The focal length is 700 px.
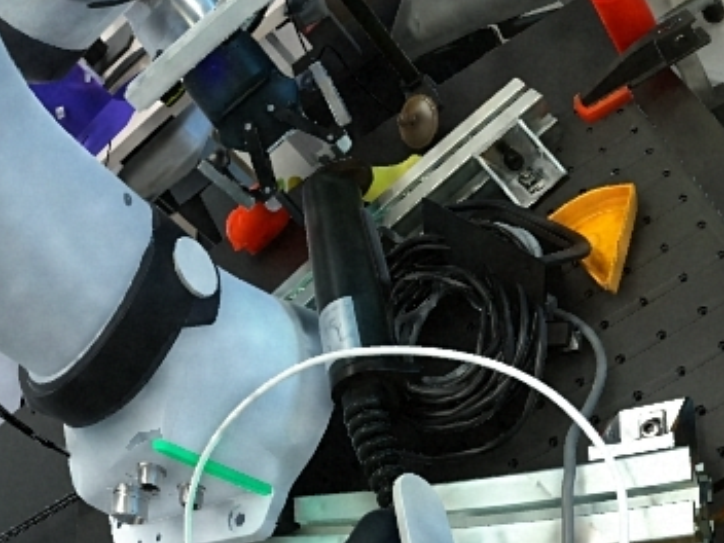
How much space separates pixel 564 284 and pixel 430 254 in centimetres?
9.2

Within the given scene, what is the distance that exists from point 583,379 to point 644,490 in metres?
0.095

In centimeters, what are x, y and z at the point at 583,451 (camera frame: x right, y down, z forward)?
(11.0, 9.2, 33.6)

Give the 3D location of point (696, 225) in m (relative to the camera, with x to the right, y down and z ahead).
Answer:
(0.187, -0.026, 0.363)

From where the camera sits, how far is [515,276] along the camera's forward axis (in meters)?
0.370

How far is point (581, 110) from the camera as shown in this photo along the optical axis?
466mm

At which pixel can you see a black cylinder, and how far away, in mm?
(350, 299), 406 mm

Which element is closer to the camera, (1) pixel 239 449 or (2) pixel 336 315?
(1) pixel 239 449

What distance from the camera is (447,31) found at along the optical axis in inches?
46.48

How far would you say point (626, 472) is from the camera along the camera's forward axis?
0.273 m

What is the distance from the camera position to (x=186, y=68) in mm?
506

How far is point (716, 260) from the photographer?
0.342 m

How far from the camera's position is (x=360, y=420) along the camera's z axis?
35.9cm

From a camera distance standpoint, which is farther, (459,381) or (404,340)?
(404,340)

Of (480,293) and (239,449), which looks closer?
(239,449)

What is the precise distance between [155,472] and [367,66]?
149.7cm

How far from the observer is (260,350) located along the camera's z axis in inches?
14.91

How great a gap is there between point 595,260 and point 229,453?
233 mm

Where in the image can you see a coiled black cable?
[527, 348]
